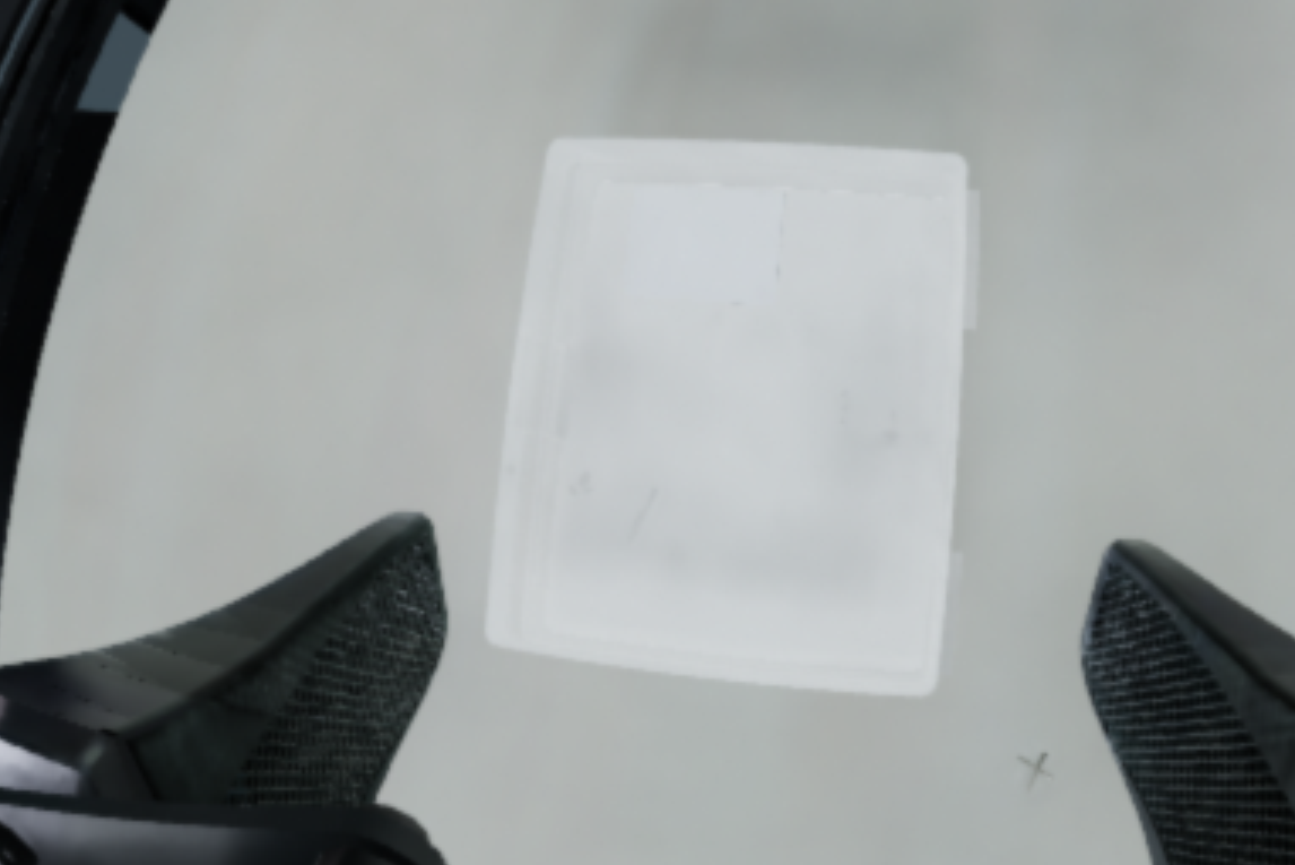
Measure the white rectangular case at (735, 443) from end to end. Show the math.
Real span ≈ 10.6 cm
Endpoints: (716, 678), (761, 143)
Span in pixels = √((761 − 716)² + (678 − 143)²) = 537 px
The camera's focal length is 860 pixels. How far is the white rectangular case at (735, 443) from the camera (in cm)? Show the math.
Depth = focal length × real span ÷ span in pixels = 860 × 10.6 ÷ 537 = 17.0 cm
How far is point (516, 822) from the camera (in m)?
0.178
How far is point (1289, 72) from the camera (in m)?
0.195
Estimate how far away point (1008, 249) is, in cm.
19.3
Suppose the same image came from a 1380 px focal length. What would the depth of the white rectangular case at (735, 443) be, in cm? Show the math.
Depth = focal length × real span ÷ span in pixels = 1380 × 10.6 ÷ 537 = 27.2 cm
